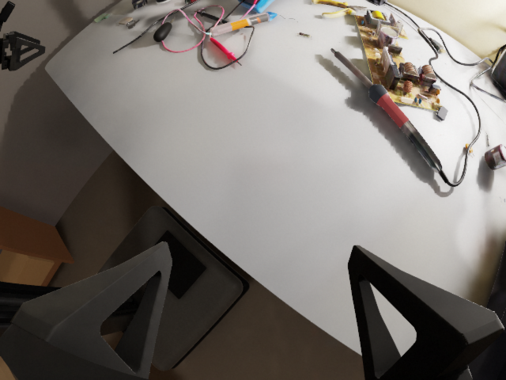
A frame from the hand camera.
(1) Which way should you move, and how far in each direction, so you point directly at the solder wire tube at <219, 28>, in cm?
Solution: left 7.6 cm and up 16.4 cm
(2) how far till the fingertips are even with the circuit board at <404, 88>
In cm, please.
Solution: ~26.4 cm
(3) Which way, and how far, should the hand shift sideways to be centered on the circuit board at <404, 88>, in cm?
Solution: right 21.9 cm
(4) Find: distance between gripper tips and the black cord at <429, 61>. In cm, please.
Solution: ~43.2 cm
(5) I'm aiming for the soldering iron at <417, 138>: left or right from here?
Solution: right
(6) Is point <397, 95> less than 20 cm away from the gripper tips or not?
Solution: no
